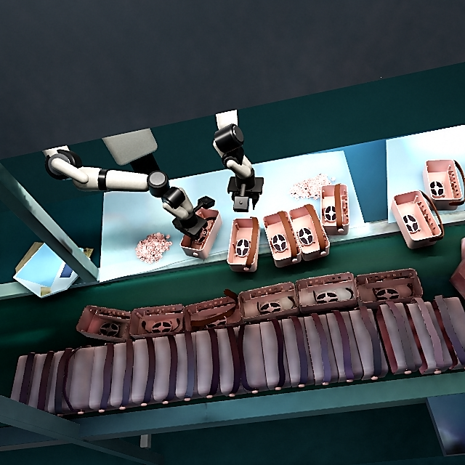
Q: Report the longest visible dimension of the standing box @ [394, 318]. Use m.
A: 0.182 m
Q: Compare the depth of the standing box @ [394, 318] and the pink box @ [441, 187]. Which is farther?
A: the pink box
